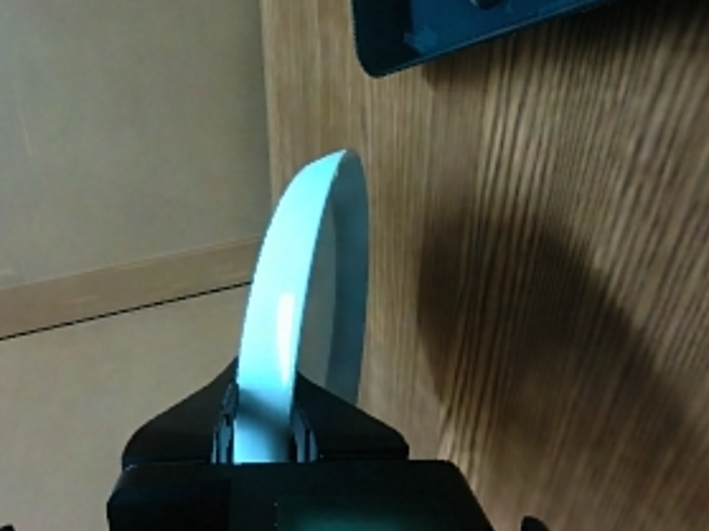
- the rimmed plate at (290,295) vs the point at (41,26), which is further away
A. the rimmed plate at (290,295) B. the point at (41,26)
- B. the point at (41,26)
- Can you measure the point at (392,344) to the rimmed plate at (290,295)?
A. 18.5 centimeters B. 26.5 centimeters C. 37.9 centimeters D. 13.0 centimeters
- B. 26.5 centimeters
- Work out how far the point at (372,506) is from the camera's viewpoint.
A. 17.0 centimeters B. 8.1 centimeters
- B. 8.1 centimeters
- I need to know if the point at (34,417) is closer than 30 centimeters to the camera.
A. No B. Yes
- A. No
